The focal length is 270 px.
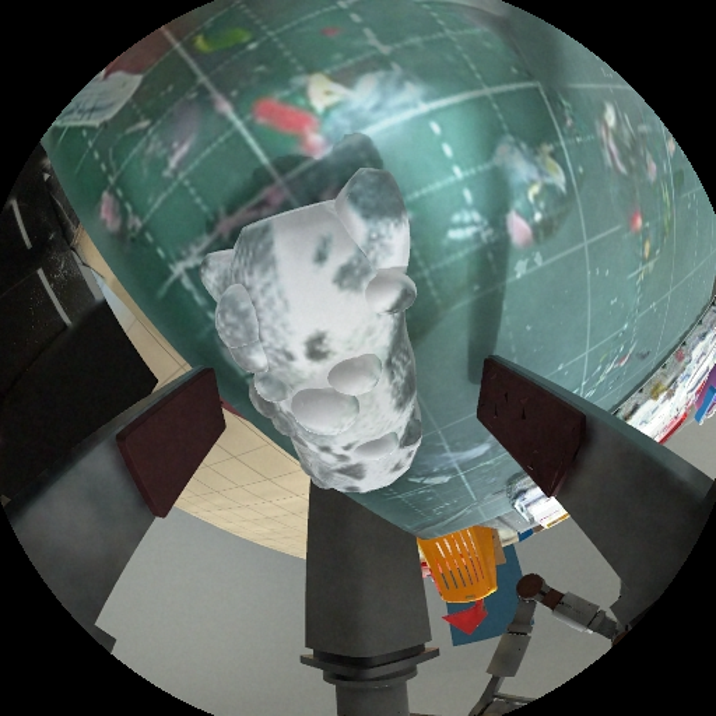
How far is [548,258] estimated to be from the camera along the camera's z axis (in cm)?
6.1

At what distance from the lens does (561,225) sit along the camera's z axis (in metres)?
0.055

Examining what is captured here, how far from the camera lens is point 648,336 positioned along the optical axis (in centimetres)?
8.0

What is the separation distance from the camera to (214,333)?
2.80 inches

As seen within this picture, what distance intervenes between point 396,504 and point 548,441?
0.125 metres

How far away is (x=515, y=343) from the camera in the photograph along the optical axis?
0.259 ft

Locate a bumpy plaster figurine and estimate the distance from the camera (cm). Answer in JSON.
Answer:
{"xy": [344, 332], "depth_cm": 4.3}

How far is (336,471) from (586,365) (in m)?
0.114

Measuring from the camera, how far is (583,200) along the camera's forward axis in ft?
0.161

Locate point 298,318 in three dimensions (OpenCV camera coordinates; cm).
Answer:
(-0.9, -0.6, 4.0)

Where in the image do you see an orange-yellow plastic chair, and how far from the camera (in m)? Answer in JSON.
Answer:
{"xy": [490, 579], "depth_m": 0.702}

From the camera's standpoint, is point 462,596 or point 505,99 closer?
point 505,99

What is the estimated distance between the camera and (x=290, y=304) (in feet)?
0.129

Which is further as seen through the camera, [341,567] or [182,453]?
[341,567]

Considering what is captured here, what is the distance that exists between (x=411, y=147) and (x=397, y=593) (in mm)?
431

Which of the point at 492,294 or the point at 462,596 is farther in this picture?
the point at 462,596

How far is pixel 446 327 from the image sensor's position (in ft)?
0.244

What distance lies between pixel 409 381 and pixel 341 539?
1.186 ft

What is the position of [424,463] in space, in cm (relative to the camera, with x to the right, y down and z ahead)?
(3.2, 5.1, 11.8)
